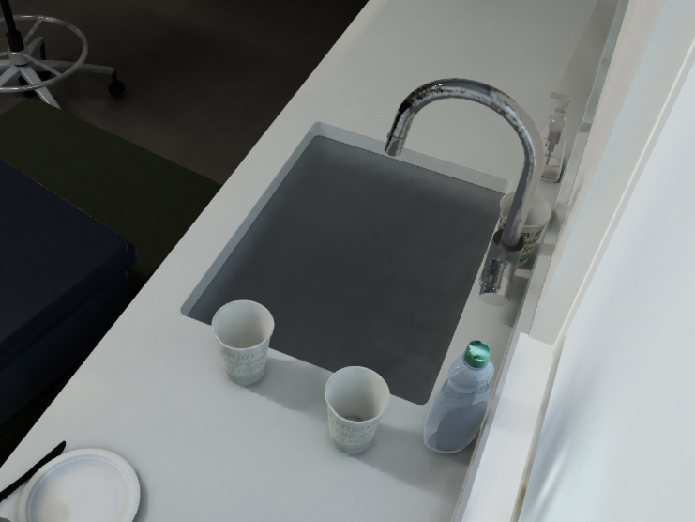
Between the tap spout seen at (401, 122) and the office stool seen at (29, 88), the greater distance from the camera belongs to the office stool.
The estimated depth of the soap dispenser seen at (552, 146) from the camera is one thousand four hundred seventy millimetres.
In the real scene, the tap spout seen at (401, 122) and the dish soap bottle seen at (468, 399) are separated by four hundred twenty-six millimetres, point to point.
